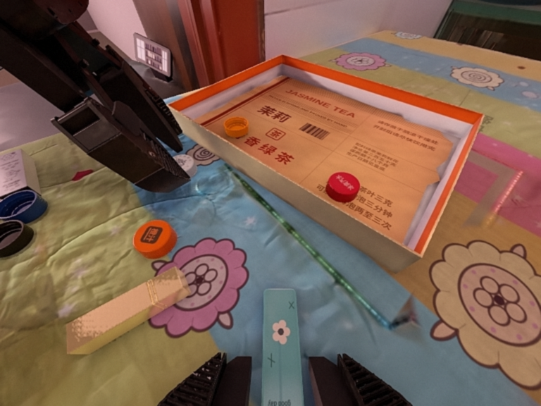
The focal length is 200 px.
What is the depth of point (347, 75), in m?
0.303
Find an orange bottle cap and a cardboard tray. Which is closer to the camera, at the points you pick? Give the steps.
Orange bottle cap: at (152, 232), depth ≈ 16.6 cm
Cardboard tray: at (320, 142), depth ≈ 25.3 cm
Comparison: 16.6 < 25.3
Answer: orange bottle cap
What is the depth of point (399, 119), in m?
0.284
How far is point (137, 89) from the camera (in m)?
0.175
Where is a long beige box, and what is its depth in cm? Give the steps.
Pixel: (168, 281)
Opposite edges: (160, 273), (176, 302)
Size in pixels = √((176 - 160)² + (302 - 273)²) = 33 px
Actual size ≈ 2.4 cm
Depth = focal length × actual size / size in pixels = 200 × 2.4 / 33 = 14.5 cm
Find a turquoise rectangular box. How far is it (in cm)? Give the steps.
Pixel: (284, 361)
Opposite edges: (262, 347), (299, 347)
Size in pixels = 299 - 262 = 37 px
Actual size ≈ 2.2 cm
Depth = focal length × actual size / size in pixels = 200 × 2.2 / 37 = 11.9 cm
